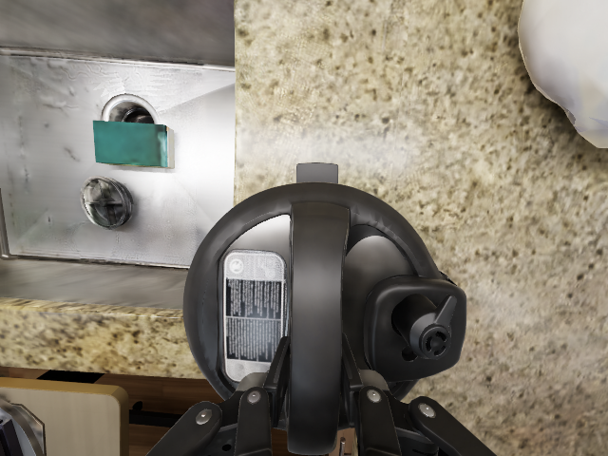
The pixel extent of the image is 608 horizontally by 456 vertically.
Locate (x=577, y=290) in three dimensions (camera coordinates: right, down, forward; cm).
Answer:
(33.9, 7.7, 23.1)

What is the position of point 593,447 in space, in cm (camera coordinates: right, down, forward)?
(40.7, 30.9, 26.2)

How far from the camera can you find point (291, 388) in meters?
0.09

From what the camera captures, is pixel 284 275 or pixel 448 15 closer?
pixel 284 275

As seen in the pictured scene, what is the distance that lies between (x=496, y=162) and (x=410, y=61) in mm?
148

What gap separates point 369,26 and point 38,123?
59.2 centimetres

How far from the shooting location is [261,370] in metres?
0.15

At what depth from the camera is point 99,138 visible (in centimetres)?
32.8

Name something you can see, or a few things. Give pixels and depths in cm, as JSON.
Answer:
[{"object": "sink stopper", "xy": [110, 206], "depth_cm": 35.5}, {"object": "green sponge", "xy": [141, 142], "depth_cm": 32.9}]

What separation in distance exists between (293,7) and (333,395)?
1.074 ft

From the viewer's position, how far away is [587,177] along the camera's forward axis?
21.3 cm

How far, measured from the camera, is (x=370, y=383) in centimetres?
8.9

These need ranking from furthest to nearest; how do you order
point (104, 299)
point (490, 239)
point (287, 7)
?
point (104, 299)
point (490, 239)
point (287, 7)

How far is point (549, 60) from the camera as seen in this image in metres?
0.16

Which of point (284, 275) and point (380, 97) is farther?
point (380, 97)

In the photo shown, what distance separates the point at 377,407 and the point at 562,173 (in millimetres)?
329

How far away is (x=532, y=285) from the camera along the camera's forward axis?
23.0cm

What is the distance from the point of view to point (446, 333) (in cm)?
11.0
